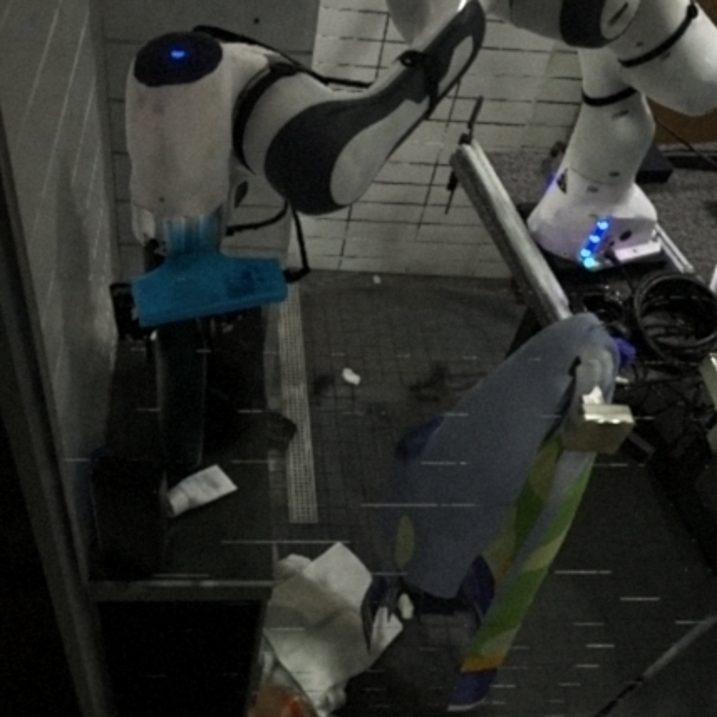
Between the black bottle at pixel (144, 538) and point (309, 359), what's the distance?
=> 1.56 metres
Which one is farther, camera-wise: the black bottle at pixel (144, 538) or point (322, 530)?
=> Point (322, 530)
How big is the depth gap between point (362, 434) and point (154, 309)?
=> 1.56 metres
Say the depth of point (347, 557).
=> 1.95 metres
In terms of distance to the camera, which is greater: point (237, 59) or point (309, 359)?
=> Point (309, 359)
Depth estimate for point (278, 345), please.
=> 2.39 metres
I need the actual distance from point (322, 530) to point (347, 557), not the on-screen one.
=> 0.11 metres
